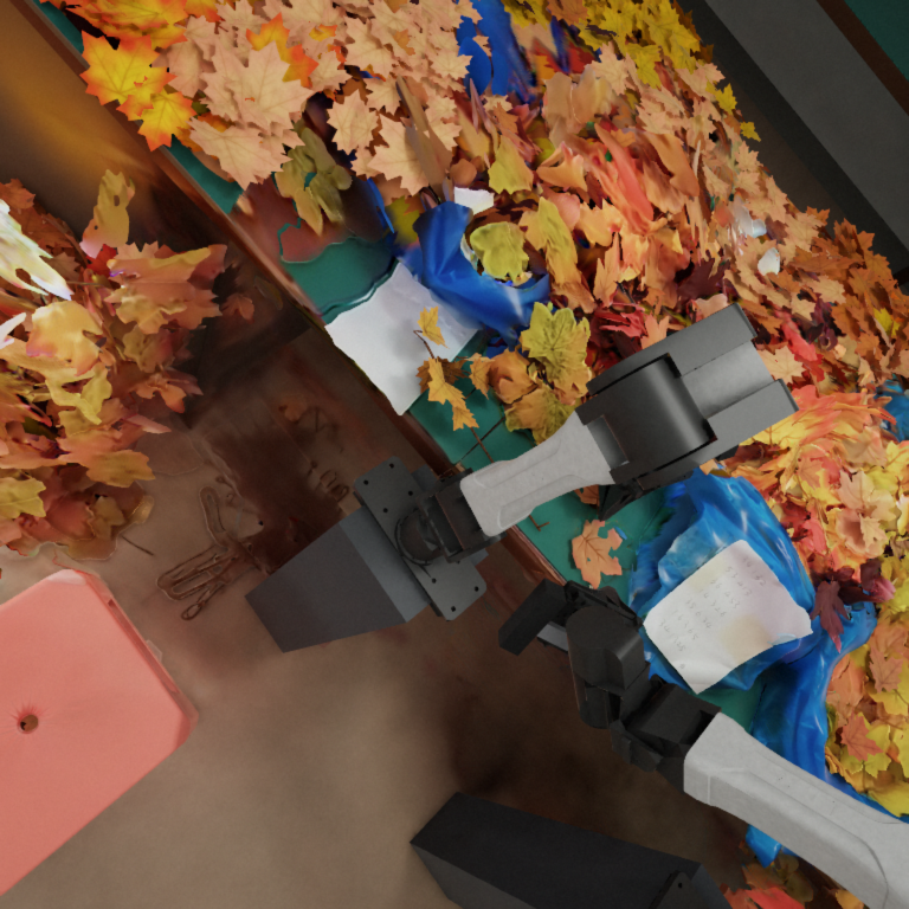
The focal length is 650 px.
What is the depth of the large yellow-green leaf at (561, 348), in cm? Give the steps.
True span: about 7.7 cm
Edge pixels: (541, 363), (585, 332)
Span in pixels = sqrt((585 - 541)^2 + (363 - 332)^2) = 54 px
Depth = focal length * true span / span in pixels = 650 * 7.7 / 54 = 92.7 cm
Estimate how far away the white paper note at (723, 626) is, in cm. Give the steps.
True span: about 17.4 cm
Edge pixels: (673, 667), (779, 581)
Span in pixels = sqrt((779 - 673)^2 + (667 - 581)^2) = 136 px
Depth = focal length * true span / span in pixels = 650 * 17.4 / 136 = 83.2 cm
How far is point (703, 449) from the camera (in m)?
0.45
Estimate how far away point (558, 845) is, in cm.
103.2
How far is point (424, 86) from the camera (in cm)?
93.6
